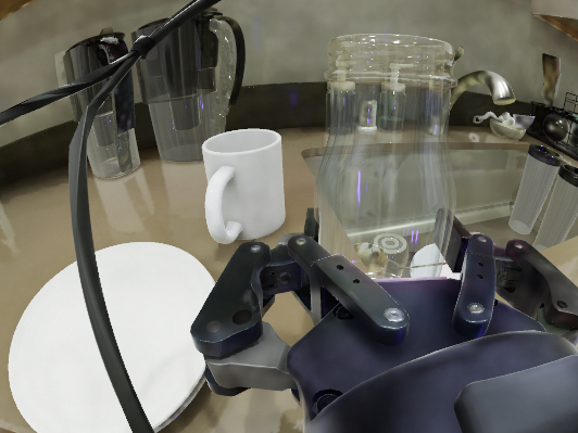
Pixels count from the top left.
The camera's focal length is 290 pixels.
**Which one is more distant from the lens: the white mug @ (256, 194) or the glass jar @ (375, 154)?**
white mug

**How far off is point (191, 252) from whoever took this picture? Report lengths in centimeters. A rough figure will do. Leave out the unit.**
29

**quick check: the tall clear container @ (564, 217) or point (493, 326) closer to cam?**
point (493, 326)

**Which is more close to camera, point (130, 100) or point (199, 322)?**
point (199, 322)

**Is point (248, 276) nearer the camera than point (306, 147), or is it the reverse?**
point (248, 276)

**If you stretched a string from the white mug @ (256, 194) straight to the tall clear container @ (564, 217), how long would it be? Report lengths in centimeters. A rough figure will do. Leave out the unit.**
67

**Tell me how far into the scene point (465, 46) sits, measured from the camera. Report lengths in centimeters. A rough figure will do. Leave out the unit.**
60

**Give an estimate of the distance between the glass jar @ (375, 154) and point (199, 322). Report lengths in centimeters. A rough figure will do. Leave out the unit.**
9

